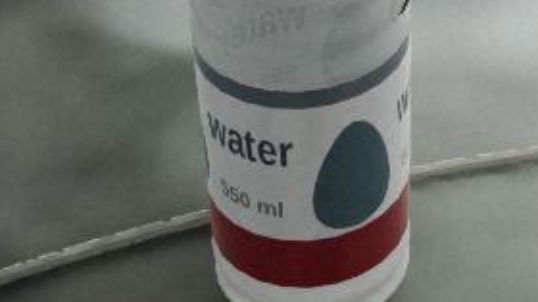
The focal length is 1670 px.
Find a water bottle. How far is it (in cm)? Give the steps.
Location: (310, 112)
Edges: (192, 43), (410, 35)
Size in the image = sqrt((410 - 192)^2 + (43 - 35)^2) = 218 px
Physical size ≈ 6.2 cm
Distance = focal length * physical size / size in the image = 1670 * 6.2 / 218 = 47.5 cm
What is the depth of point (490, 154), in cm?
59.4
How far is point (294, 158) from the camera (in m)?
0.478
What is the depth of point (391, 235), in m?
0.520
